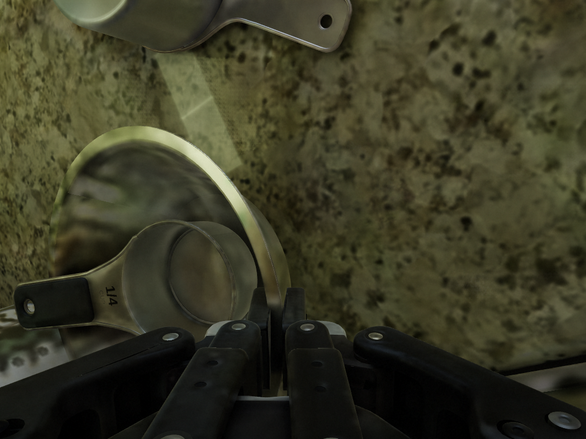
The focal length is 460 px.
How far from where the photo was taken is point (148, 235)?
0.674 ft

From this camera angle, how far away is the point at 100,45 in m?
0.275

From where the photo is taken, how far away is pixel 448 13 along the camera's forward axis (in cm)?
18.1

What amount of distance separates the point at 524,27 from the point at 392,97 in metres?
0.054

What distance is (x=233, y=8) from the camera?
22.2 cm

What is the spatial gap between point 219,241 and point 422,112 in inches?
3.96

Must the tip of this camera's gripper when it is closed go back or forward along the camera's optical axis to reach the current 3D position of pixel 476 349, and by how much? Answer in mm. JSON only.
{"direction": "forward", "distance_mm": 21}

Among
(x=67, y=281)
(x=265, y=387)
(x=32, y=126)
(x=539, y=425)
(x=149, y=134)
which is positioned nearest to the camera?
(x=539, y=425)

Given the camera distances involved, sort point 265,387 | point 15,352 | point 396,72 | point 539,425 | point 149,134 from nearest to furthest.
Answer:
point 539,425 < point 265,387 < point 149,134 < point 396,72 < point 15,352

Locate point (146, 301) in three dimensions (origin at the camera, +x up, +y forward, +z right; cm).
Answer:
(-3.9, 21.8, -6.9)

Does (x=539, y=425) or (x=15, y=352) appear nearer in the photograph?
(x=539, y=425)

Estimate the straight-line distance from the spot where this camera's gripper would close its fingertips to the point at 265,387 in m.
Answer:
0.038

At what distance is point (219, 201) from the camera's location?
0.222m

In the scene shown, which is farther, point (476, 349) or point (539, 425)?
point (476, 349)

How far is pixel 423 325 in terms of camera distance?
206mm

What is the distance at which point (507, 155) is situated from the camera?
0.178 meters

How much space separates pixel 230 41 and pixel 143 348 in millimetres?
167

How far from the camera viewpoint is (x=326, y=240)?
22.2 centimetres

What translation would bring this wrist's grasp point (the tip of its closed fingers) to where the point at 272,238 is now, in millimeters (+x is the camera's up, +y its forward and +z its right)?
(28, 8, -3)

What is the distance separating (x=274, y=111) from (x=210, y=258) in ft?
0.257

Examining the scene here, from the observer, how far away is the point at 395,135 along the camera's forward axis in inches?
7.80

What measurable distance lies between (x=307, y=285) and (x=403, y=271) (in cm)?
5.1

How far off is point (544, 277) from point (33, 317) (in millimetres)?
230

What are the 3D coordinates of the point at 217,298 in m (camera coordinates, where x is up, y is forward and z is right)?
(-0.038, 0.222, -0.037)

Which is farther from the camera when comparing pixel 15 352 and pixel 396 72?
pixel 15 352

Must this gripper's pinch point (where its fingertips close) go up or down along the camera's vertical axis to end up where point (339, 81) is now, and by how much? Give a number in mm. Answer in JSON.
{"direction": "up", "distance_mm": 97}

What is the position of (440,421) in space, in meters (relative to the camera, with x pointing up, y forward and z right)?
(-0.046, 0.105, 0.034)
